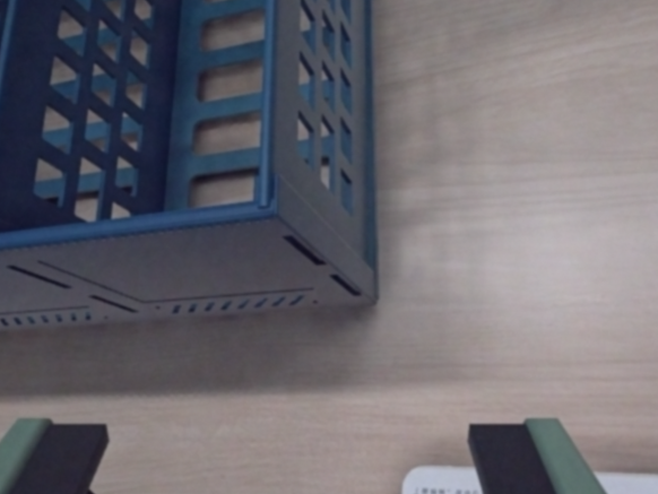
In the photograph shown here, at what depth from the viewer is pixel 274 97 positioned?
0.493 ft

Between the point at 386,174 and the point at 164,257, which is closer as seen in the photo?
the point at 164,257

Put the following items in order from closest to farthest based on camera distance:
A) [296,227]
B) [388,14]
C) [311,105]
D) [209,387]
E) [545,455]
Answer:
[545,455] < [296,227] < [311,105] < [209,387] < [388,14]

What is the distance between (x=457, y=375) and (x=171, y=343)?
0.11 metres

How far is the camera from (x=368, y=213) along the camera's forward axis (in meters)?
0.23

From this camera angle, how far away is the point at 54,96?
201 mm

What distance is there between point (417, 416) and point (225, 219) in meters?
0.10

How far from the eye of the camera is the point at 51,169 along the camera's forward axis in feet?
0.95

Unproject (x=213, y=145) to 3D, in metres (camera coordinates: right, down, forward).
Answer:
(-0.047, -0.041, 0.264)

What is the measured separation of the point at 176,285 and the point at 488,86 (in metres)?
0.13

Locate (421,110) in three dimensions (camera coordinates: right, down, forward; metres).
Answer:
(0.033, -0.050, 0.239)

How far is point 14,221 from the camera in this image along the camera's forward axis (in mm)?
180

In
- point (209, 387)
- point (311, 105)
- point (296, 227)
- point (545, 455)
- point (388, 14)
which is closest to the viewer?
point (545, 455)

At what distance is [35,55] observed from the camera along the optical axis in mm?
195

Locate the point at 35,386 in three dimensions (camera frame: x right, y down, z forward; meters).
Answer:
(-0.116, 0.055, 0.256)

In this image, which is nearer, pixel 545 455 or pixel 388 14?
pixel 545 455

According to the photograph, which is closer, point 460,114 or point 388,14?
point 460,114

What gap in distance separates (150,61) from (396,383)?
0.508 feet

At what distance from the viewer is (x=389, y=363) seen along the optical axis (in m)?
0.21

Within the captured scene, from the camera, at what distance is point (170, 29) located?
0.27 m

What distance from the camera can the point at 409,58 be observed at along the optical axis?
0.25 metres

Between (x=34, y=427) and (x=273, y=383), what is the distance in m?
0.14

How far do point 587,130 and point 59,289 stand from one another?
177 millimetres
